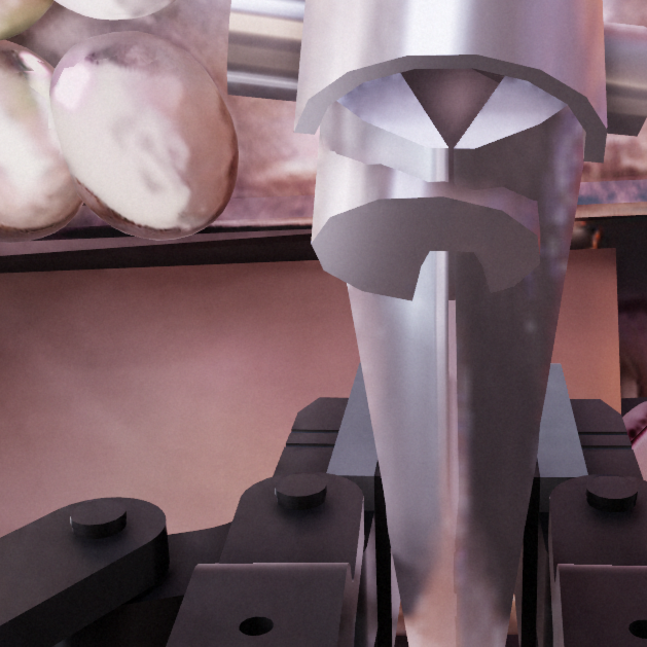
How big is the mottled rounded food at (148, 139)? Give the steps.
Actual size: about 9.1 cm
Edges: (112, 31), (181, 237)
Size in the image = sqrt((181 - 112)^2 + (237 - 31)^2) = 217 px
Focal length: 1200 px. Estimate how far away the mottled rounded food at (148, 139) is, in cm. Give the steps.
Depth = focal length * actual size / size in the image = 1200 * 9.1 / 217 = 50.3 cm
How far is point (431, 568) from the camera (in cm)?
10.3
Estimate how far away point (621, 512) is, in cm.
11.5
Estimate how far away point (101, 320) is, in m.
0.550
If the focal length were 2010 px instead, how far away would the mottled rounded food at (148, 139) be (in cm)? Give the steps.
Depth = focal length * actual size / size in the image = 2010 * 9.1 / 217 = 84.3 cm
